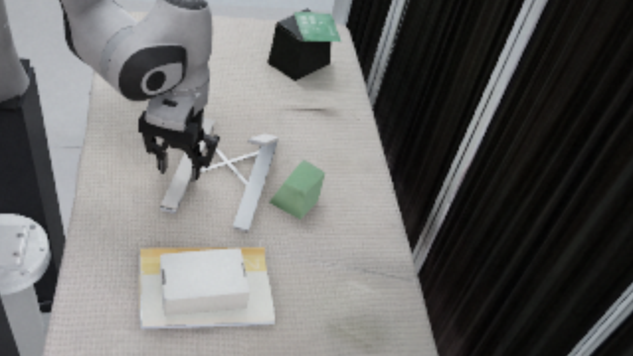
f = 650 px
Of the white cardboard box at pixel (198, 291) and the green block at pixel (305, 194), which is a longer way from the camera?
That would be the green block.
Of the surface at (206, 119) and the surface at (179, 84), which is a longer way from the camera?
That would be the surface at (206, 119).
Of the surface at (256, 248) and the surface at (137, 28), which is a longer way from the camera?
That would be the surface at (256, 248).
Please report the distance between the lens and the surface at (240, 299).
I'd say 38.4 inches.
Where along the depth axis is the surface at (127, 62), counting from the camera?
35.4 inches, roughly.
